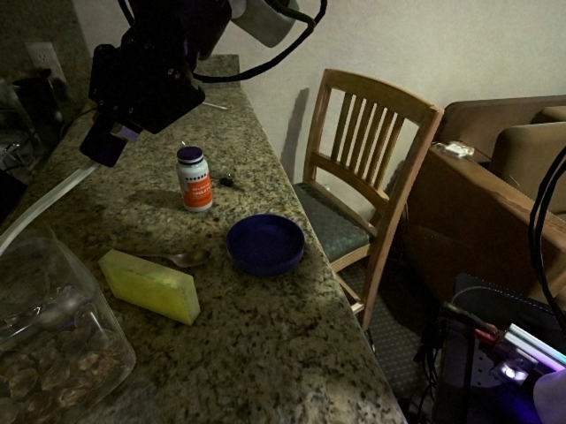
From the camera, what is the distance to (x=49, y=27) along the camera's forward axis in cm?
88.5

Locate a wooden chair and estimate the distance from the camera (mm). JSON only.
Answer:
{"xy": [340, 247], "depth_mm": 978}

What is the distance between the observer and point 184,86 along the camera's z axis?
0.763ft

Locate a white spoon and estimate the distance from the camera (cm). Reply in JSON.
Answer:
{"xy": [11, 232], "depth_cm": 23.7}

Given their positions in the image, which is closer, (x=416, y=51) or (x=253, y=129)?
(x=253, y=129)

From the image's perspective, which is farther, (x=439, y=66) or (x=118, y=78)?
(x=439, y=66)

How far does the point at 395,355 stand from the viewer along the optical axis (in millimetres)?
1342

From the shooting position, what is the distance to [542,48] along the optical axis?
134.4 cm

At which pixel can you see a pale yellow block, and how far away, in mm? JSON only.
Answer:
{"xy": [155, 291], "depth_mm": 352}

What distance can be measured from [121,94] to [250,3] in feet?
0.448

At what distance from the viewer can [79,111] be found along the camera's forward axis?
103.4 centimetres

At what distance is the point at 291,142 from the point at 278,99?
197 millimetres

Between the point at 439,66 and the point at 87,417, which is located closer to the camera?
the point at 87,417

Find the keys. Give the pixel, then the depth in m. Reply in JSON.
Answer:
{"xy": [224, 179], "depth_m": 0.612}

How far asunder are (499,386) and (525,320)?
0.642 ft

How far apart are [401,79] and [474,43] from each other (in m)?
0.323

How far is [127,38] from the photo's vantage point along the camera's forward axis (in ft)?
0.898

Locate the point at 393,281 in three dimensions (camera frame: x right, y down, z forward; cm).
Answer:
(59.2, 37.3, 166.4)

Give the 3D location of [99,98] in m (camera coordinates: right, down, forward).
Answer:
(-0.161, -0.099, 0.271)

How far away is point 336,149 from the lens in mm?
1164

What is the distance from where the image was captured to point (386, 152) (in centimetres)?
97.4
